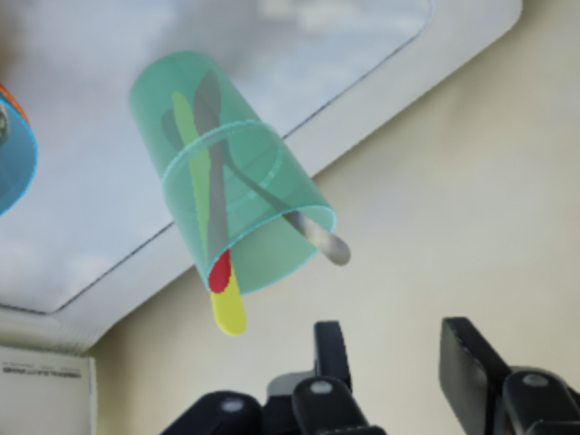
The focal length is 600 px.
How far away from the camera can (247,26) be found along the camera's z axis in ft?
1.300

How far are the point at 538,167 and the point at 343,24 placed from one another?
260 millimetres

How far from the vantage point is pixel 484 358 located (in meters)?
0.139

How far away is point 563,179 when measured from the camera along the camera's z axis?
1.881 feet

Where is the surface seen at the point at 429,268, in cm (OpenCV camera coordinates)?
(13.7, 5.1, 59.5)

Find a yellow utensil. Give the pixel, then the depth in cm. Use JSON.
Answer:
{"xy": [230, 321], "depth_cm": 32.7}

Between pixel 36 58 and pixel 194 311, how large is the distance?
0.396 metres

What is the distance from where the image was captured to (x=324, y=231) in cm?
36.4

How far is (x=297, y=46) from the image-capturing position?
438mm

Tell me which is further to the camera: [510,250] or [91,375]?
[91,375]

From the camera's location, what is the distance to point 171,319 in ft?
2.252

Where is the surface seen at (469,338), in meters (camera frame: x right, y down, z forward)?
(0.045, 0.030, 0.150)

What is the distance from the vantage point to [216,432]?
0.352 ft

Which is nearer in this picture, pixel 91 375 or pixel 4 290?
pixel 4 290

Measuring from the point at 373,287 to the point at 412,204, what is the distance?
9.4 centimetres

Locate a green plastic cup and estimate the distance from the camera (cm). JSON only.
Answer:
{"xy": [196, 167], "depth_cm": 33.1}

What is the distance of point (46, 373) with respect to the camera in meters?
0.564

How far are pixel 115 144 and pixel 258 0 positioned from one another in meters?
0.135
